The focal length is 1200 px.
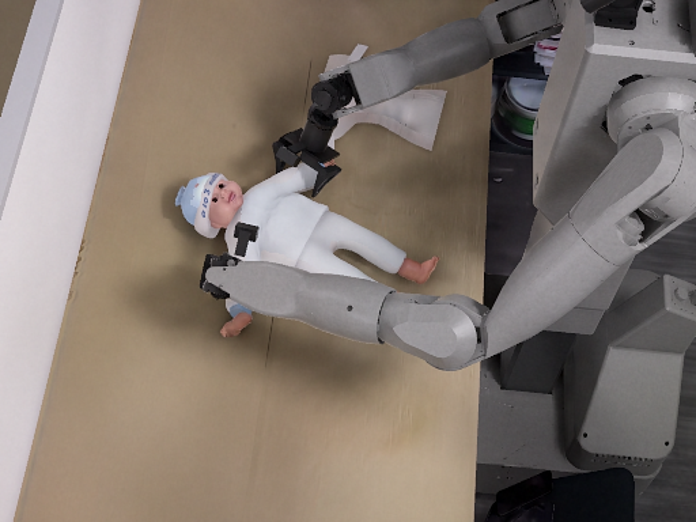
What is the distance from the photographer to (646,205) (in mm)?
1760

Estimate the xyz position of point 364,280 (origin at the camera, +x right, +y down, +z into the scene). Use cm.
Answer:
(2.9, 3.3, 202.2)

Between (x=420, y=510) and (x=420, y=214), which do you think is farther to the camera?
(x=420, y=214)

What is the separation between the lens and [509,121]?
3.305 meters

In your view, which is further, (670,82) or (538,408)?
(538,408)

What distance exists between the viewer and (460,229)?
8.160ft

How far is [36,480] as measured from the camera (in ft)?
7.090

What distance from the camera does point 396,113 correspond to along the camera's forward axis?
2.624 metres

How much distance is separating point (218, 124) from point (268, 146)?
0.122 metres

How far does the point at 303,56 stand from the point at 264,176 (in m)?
0.338

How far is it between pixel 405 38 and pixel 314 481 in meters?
1.081

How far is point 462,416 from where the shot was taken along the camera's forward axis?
7.454 ft

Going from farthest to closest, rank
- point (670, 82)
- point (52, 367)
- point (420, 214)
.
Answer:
point (420, 214), point (52, 367), point (670, 82)

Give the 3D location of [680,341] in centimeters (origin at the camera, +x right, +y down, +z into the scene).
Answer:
(71.4, 17.4, 258.5)

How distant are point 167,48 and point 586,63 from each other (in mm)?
1198

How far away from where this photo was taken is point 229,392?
227.1 cm

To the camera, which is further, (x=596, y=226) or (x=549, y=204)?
(x=549, y=204)

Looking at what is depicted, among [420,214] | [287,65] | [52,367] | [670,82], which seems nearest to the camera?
[670,82]

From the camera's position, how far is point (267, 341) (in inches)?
91.70

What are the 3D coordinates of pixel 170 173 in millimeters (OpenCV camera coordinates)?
(-371, -183, 2517)

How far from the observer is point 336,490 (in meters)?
2.184

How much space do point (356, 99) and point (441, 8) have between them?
1.674 ft

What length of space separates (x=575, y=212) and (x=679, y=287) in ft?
2.526
